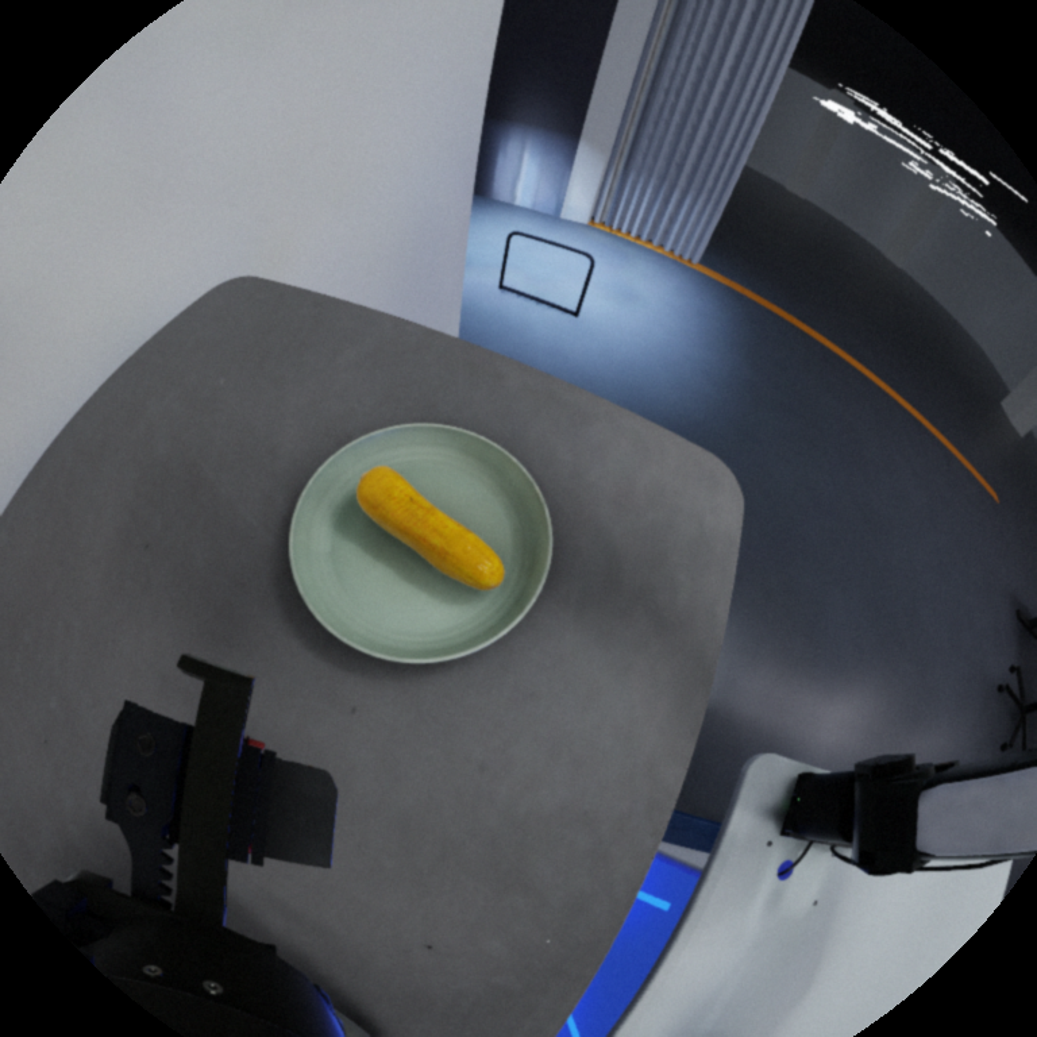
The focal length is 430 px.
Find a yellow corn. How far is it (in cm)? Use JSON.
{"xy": [482, 567], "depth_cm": 28.1}
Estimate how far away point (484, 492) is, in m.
0.350
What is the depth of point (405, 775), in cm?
24.1
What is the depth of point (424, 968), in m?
0.168
